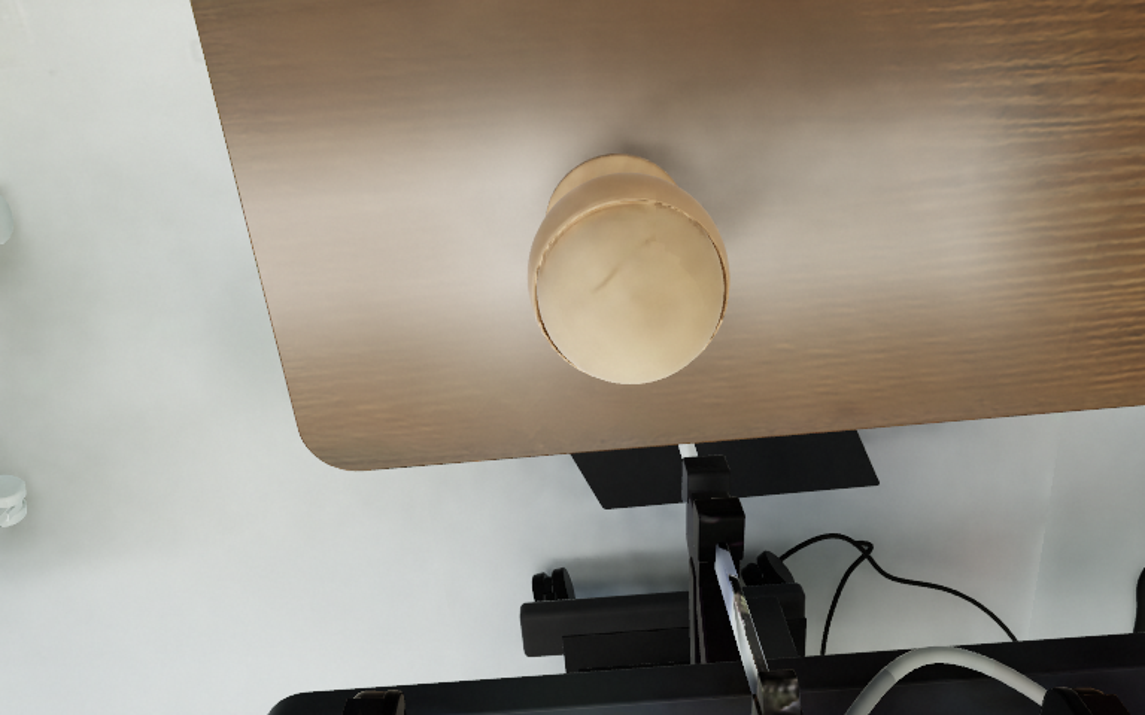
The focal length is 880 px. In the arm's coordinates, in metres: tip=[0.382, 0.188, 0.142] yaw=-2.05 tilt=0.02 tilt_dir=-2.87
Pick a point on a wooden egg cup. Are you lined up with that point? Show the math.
Wooden egg cup: at (640, 176)
Spot straight below the gripper: (634, 311)
Gap right in the image: about -0.003 m
Gap up in the image: about 0.051 m
Image right, in the arm's axes = (cos(yaw), sin(yaw)) = (cos(-2.05), sin(-2.05)) = (-0.461, -0.887)
Image up, in the arm's axes = (-sin(yaw), cos(yaw)) = (0.887, -0.461)
Move = gap right * image right + gap up * image up = -0.003 * (-0.461, -0.887) + 0.051 * (0.887, -0.461) = (0.047, -0.021) m
Target = tip + move = (0.382, 0.188) + (0.047, -0.021) = (0.429, 0.167) m
Length of the move = sqrt(0.047^2 + (-0.021)^2) = 0.051 m
Lined up (within 0.02 m)? 0.051 >= 0.02, so no
